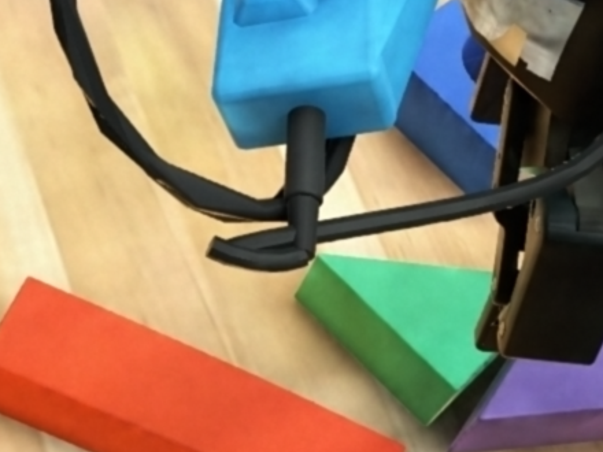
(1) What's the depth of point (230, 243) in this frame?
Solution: Approximately 27.5 centimetres
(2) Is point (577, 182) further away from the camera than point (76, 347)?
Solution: No
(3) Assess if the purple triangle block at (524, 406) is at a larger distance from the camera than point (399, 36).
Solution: Yes
